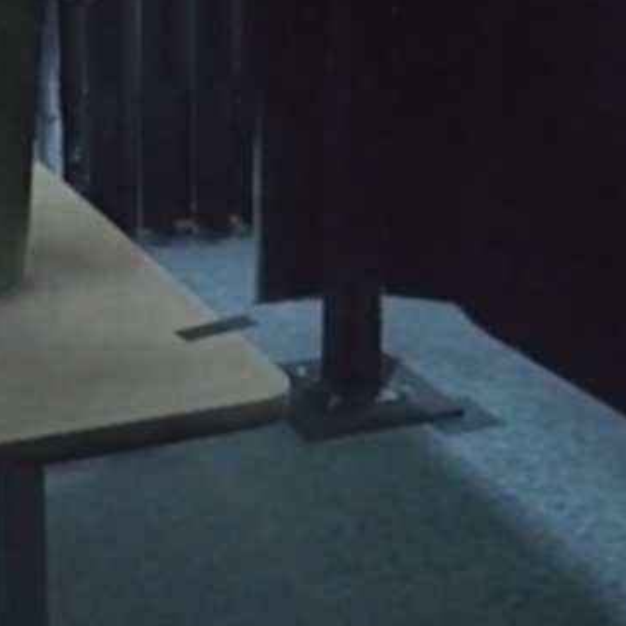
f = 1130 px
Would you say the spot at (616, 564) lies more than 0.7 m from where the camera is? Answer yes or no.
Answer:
Yes.
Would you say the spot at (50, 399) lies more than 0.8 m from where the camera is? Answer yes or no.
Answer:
No.
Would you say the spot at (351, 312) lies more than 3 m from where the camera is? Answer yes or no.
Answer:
No.
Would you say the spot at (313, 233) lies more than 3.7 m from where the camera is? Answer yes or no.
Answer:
No.
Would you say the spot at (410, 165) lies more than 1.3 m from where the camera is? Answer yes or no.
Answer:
Yes.
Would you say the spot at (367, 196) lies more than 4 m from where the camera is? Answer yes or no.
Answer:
No.
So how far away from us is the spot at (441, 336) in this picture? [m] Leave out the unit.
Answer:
2.36
